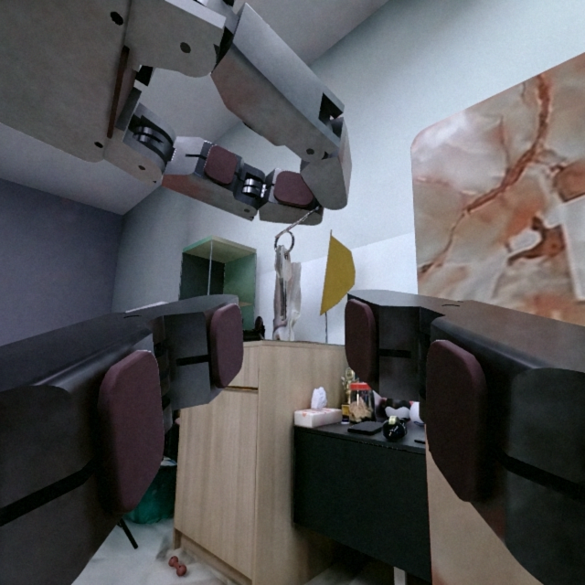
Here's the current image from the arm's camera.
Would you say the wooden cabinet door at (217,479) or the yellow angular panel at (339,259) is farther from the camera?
yellow angular panel
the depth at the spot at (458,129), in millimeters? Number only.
436
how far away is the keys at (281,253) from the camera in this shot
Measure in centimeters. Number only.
22.1
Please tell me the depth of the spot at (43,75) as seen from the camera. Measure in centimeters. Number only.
17.7
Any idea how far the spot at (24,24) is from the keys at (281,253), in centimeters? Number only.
16.6
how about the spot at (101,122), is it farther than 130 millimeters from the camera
yes
